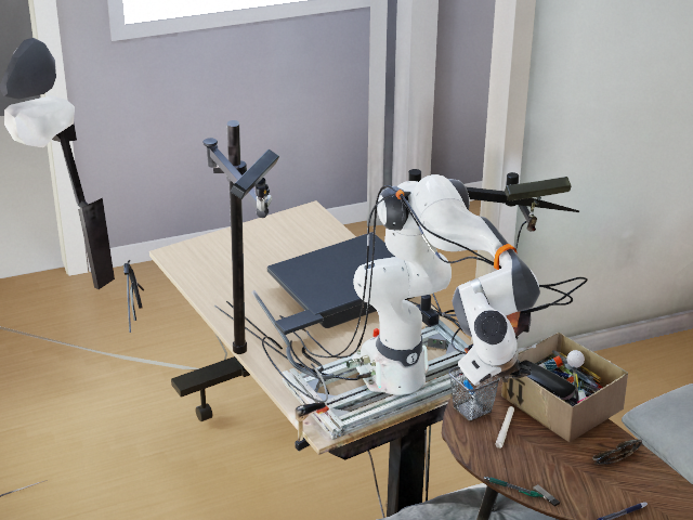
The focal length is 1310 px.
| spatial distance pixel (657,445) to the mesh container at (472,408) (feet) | 2 |
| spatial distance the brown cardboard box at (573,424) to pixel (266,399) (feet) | 6 |
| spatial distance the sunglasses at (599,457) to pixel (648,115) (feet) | 6 |
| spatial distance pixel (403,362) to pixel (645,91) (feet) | 5 |
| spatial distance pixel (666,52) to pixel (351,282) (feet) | 5 |
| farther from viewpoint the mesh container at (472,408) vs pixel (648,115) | pixel (648,115) |
